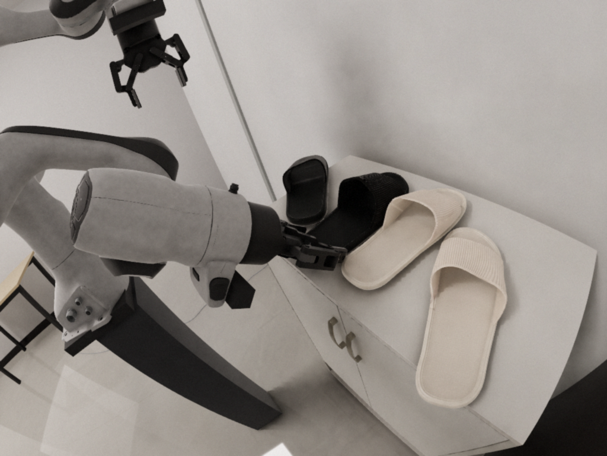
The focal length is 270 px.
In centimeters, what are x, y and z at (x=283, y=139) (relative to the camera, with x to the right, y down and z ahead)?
(-7.4, -32.3, 94.5)

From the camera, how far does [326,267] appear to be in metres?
0.325

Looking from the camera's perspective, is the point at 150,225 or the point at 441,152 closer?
the point at 150,225

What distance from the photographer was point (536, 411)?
153mm

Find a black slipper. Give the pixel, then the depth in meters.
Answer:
[307,196], 0.548 meters

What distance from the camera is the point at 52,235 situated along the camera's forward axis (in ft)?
1.079

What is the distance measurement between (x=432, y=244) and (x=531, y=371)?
0.761 ft

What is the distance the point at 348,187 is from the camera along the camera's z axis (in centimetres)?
48.1

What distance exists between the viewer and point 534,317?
0.751ft

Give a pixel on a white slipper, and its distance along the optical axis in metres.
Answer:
(416, 221), 0.404 metres

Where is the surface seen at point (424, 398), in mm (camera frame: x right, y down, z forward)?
(116, 163, 205)

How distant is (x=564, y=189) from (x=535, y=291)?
0.168m

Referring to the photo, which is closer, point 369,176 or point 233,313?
point 369,176

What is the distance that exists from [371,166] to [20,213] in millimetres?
706

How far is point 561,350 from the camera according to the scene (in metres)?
0.184

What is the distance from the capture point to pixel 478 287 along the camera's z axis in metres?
0.284

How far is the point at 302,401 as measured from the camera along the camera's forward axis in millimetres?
1018

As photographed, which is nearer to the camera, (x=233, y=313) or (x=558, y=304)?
(x=558, y=304)

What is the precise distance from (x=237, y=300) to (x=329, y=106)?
0.539 m
